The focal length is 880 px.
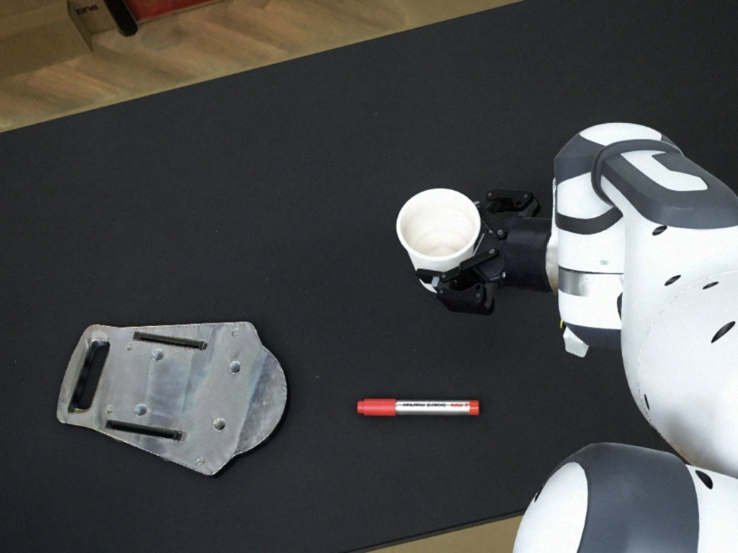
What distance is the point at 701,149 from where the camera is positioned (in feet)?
3.666

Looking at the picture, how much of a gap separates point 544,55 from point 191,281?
1.870ft

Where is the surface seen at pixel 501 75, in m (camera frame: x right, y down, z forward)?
(0.182, -0.276, 1.207)

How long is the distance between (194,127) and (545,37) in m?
0.505

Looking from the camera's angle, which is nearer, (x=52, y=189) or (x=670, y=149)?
(x=670, y=149)

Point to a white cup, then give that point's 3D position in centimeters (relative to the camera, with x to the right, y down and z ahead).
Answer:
[445,230], at (8.8, -5.4, 101.3)

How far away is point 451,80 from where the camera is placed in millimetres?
1215

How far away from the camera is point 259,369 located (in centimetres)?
104.9

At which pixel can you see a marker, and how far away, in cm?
[473, 405], 99.9 cm

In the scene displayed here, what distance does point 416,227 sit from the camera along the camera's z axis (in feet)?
3.255

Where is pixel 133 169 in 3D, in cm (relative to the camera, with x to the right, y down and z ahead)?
(-32.7, -14.9, 122.3)

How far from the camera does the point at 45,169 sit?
4.079 ft

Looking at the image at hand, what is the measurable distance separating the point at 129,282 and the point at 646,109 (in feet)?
2.341

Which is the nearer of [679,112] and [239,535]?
[239,535]

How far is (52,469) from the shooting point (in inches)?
41.42

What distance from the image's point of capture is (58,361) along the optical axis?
3.649 ft

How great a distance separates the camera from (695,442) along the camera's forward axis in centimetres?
41.5

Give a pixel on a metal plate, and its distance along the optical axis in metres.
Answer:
[185, 377], 1.057 metres

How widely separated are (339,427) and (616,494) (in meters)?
0.709

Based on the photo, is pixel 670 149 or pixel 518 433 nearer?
pixel 670 149
